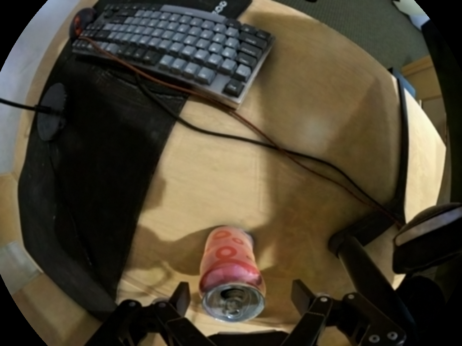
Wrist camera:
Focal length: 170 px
The black keyboard cable near (219, 135) lies to the gripper's left.
The horizontal and vertical correction to target the reddish-brown mouse cable near (272, 141) is 2 inches right and 6 inches up.
Measured at the fingertips, my distance to the spot at (108, 213) is 9 inches.
